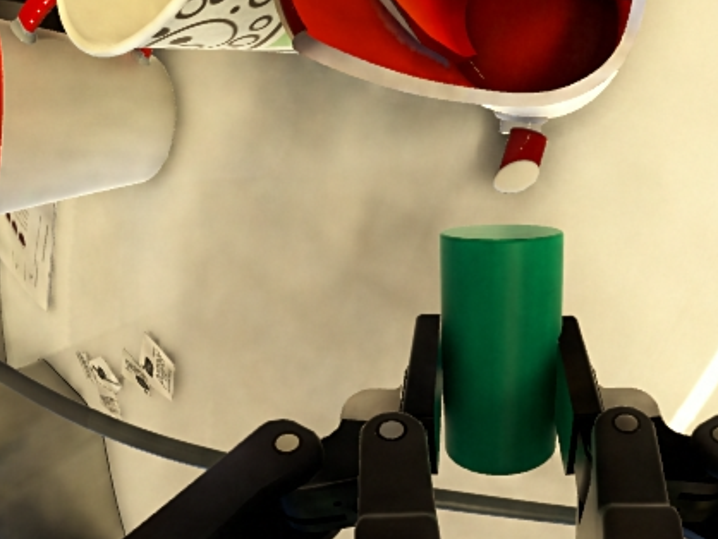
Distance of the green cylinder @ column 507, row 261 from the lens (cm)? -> 9.7 centimetres
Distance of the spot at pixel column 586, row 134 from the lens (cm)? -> 16.2 centimetres
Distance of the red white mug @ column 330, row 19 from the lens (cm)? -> 9.5 centimetres
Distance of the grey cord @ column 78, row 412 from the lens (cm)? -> 15.6 centimetres
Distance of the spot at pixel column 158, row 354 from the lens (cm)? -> 30.2 centimetres
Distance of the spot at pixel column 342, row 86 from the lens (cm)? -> 20.1 centimetres
